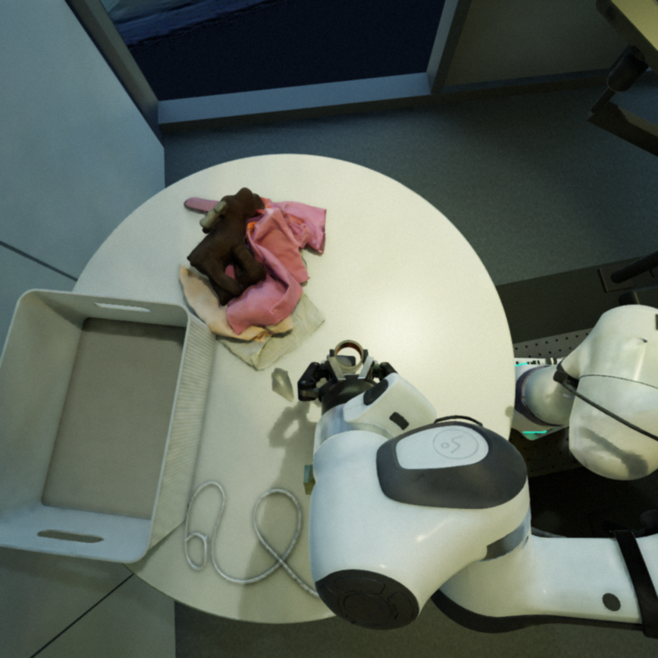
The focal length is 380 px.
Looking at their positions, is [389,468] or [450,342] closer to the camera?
[389,468]

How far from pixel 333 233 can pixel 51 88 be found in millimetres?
1117

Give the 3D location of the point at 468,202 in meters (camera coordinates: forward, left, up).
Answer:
(2.000, -0.725, 0.658)

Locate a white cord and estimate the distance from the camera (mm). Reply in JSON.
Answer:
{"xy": [316, 594], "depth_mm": 664}

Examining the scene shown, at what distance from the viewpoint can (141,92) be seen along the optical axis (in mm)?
1877

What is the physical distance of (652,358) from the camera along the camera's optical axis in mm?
516

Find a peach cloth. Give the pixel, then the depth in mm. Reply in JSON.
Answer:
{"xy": [210, 313], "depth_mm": 732}

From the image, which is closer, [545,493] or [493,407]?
[493,407]

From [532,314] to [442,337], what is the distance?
0.37m

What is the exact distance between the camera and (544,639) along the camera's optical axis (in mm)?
1595

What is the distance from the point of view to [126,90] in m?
1.72

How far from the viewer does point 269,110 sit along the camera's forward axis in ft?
6.72

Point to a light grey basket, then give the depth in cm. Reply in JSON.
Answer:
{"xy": [110, 455], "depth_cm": 72.3}

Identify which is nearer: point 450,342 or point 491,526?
point 491,526

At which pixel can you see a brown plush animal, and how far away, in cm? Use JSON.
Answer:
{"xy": [219, 244], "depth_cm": 71.5}

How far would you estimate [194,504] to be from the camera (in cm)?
70.5

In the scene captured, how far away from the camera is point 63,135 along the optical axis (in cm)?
124.5

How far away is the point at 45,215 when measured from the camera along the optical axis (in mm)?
1122

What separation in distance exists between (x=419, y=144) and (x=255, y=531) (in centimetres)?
204.1

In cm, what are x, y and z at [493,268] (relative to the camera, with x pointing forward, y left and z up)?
(192.4, -82.6, 30.1)

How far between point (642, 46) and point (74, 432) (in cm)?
106.1
